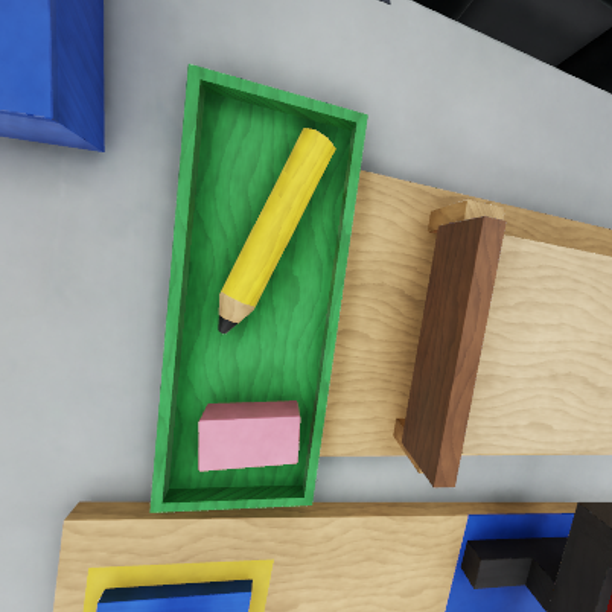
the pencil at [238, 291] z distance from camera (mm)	118
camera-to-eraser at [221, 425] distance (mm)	122
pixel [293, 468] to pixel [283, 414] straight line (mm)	35
